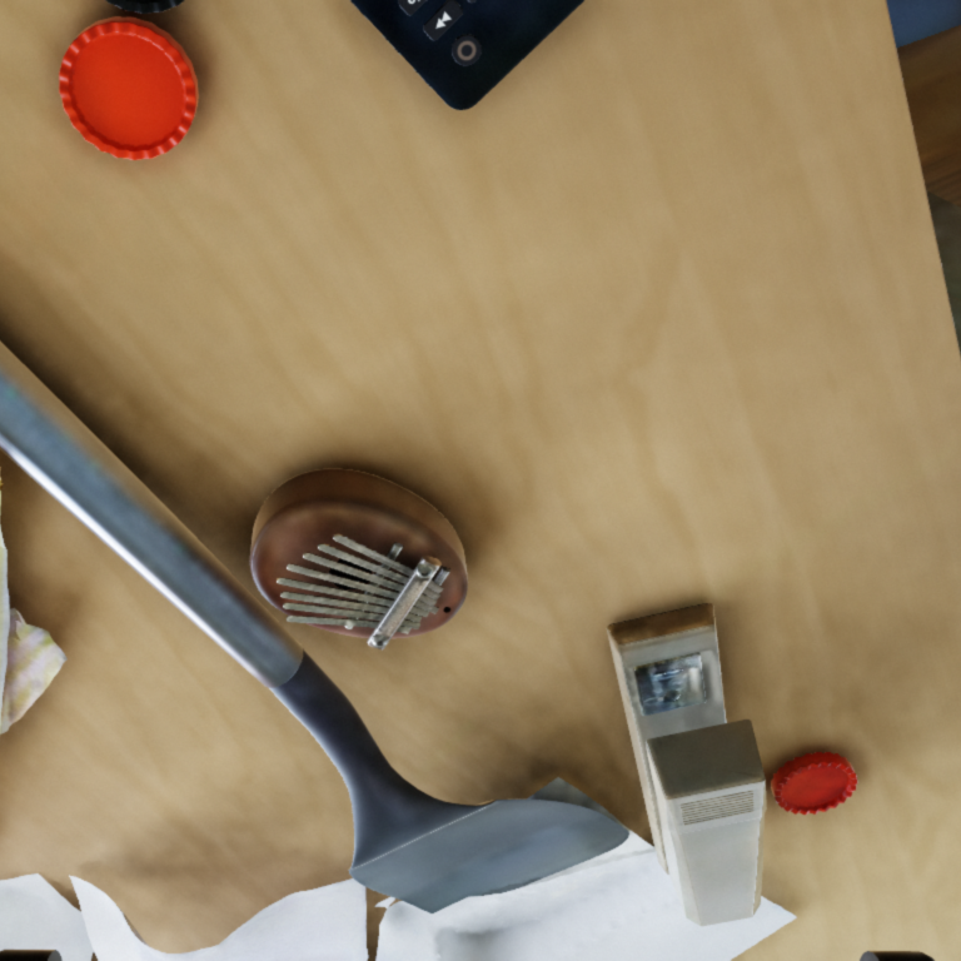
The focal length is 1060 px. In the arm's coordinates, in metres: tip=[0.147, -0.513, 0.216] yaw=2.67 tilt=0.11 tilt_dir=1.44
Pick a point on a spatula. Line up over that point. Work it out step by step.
Spatula: at (73, 466)
Going straight down, the gripper lands at: (391, 252)
Error right in the image ≈ -0.089 m
Error up in the image ≈ -0.053 m
Image right, in the arm's axes = (cos(yaw), sin(yaw)) = (cos(2.67), sin(2.67)) = (-0.891, 0.454)
Image up, in the arm's axes = (-sin(yaw), cos(yaw)) = (-0.454, -0.891)
Move = error right × image right + error up × image up = -0.089 × (-0.891, 0.454) + (-0.053) × (-0.454, -0.891) = (0.103, 0.007) m
Target = tip + move = (0.147, -0.513) + (0.103, 0.007) = (0.250, -0.506) m
Length of the move = √(0.103² + 0.007²) = 0.103 m
Already lined up (within 0.02 m)? 0.103 ≥ 0.02, so no
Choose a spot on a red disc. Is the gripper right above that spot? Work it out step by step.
Red disc: at (113, 78)
Going straight down, the gripper lands at: (391, 252)
Error right in the image ≈ -0.066 m
Error up in the image ≈ 0.047 m
Image right, in the arm's axes = (cos(yaw), sin(yaw)) = (cos(2.67), sin(2.67)) = (-0.891, 0.454)
Image up, in the arm's axes = (-sin(yaw), cos(yaw)) = (-0.454, -0.891)
Move = error right × image right + error up × image up = -0.066 × (-0.891, 0.454) + 0.047 × (-0.454, -0.891) = (0.037, -0.072) m
Target = tip + move = (0.147, -0.513) + (0.037, -0.072) = (0.184, -0.585) m
Length of the move = √(0.037² + (-0.072)²) = 0.081 m
Lined up (within 0.02 m)? 0.081 ≥ 0.02, so no
